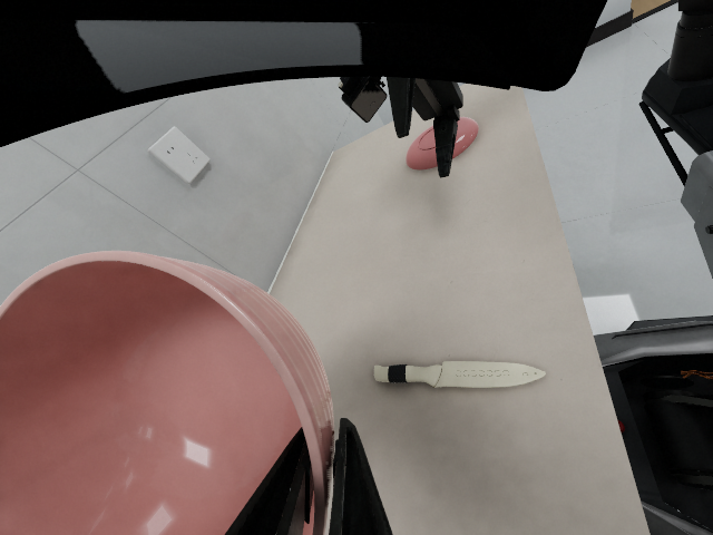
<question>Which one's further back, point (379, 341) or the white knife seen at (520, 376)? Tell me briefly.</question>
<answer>Looks like point (379, 341).</answer>
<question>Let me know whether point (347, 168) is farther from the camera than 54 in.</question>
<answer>no</answer>
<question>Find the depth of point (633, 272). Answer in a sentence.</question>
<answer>Point (633, 272) sits about 38.0 in away.</answer>
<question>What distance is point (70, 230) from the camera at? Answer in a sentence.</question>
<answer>The camera is 15.9 in from point (70, 230).</answer>
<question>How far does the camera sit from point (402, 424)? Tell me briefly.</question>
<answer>12.9 in, roughly.</answer>
